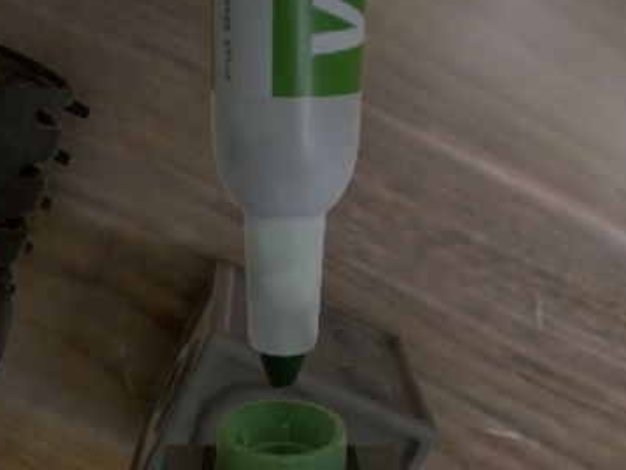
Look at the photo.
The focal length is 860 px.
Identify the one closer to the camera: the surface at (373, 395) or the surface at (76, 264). the surface at (373, 395)
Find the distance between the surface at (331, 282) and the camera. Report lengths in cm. about 22.7 cm
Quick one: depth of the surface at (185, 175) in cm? about 21.7 cm
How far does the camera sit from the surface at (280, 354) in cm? about 9.7 cm
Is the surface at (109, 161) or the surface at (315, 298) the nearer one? the surface at (315, 298)
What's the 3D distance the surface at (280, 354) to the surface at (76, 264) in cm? about 13.7 cm
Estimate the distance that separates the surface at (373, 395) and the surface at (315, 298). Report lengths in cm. about 9.5 cm
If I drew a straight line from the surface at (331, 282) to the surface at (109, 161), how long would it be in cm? about 6.5 cm
